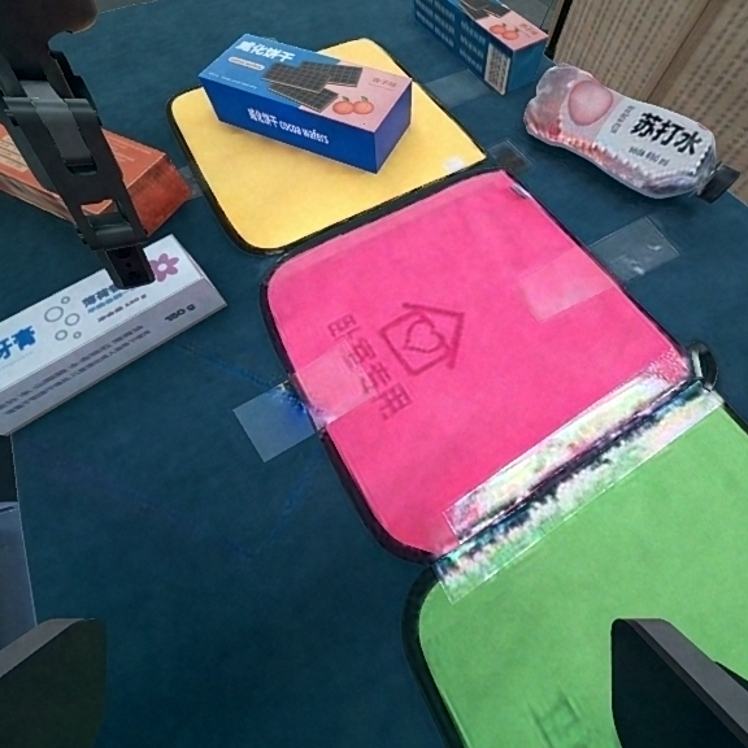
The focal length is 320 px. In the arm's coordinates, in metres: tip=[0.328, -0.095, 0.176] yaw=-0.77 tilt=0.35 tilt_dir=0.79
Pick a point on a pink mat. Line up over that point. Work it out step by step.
Pink mat: at (427, 373)
Where the gripper would land: (388, 536)
Error right in the image ~ 0.032 m
Error up in the image ~ 0.122 m
Image right, in the arm's axes = (cos(yaw), sin(yaw)) = (cos(-0.77), sin(-0.77)) = (0.718, -0.696)
Image up, in the arm's axes = (-sin(yaw), cos(yaw)) = (0.696, 0.718)
Move = error right * image right + error up * image up = 0.032 * (0.718, -0.696) + 0.122 * (0.696, 0.718) = (0.108, 0.065) m
Goal = tip + move = (0.328, -0.095) + (0.108, 0.065) = (0.436, -0.030) m
Distance to move = sqrt(0.108**2 + 0.065**2) = 0.126 m
Lined up already (within 0.02 m)? 0.126 >= 0.02, so no
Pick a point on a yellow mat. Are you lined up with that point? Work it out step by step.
Yellow mat: at (287, 195)
Where the gripper would land: (388, 536)
Error right in the image ~ -0.110 m
Error up in the image ~ 0.325 m
Image right, in the arm's axes = (cos(yaw), sin(yaw)) = (cos(-0.77), sin(-0.77)) = (0.718, -0.696)
Image up, in the arm's axes = (-sin(yaw), cos(yaw)) = (0.696, 0.718)
Move = error right * image right + error up * image up = -0.110 * (0.718, -0.696) + 0.325 * (0.696, 0.718) = (0.147, 0.310) m
Goal = tip + move = (0.328, -0.095) + (0.147, 0.310) = (0.475, 0.215) m
Distance to move = sqrt(0.147**2 + 0.310**2) = 0.343 m
Lined up (within 0.02 m)? 0.343 >= 0.02, so no
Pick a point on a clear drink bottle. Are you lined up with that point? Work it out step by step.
Clear drink bottle: at (682, 157)
Where the gripper would land: (388, 536)
Error right in the image ~ 0.267 m
Error up in the image ~ 0.315 m
Image right, in the arm's axes = (cos(yaw), sin(yaw)) = (cos(-0.77), sin(-0.77)) = (0.718, -0.696)
Image up, in the arm's axes = (-sin(yaw), cos(yaw)) = (0.696, 0.718)
Move = error right * image right + error up * image up = 0.267 * (0.718, -0.696) + 0.315 * (0.696, 0.718) = (0.411, 0.040) m
Goal = tip + move = (0.328, -0.095) + (0.411, 0.040) = (0.739, -0.055) m
Distance to move = sqrt(0.411**2 + 0.040**2) = 0.413 m
Lined up (within 0.02 m)? 0.413 >= 0.02, so no
